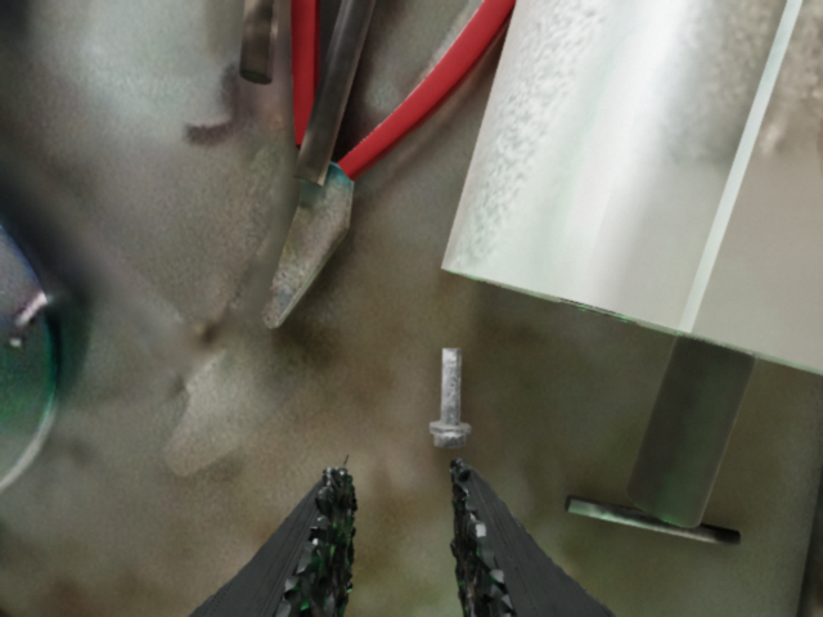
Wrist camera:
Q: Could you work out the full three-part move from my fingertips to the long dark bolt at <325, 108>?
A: Left: 20 millimetres, up: 72 millimetres, forward: 63 millimetres
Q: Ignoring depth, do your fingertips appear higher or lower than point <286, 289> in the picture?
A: Lower
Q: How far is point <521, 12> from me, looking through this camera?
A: 87 millimetres
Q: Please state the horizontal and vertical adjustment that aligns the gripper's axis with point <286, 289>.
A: Left: 34 millimetres, up: 24 millimetres
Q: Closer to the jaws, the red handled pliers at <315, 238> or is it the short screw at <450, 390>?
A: The short screw
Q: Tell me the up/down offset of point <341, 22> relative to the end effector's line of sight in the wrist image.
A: Up: 93 millimetres
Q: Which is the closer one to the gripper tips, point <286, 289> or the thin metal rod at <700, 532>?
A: Point <286, 289>
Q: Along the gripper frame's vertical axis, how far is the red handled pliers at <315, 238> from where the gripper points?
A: Up: 38 millimetres
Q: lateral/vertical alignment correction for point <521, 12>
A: Right: 24 millimetres, up: 89 millimetres
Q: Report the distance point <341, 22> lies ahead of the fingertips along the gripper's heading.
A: 70 millimetres
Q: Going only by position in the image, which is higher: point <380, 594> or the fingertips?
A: The fingertips
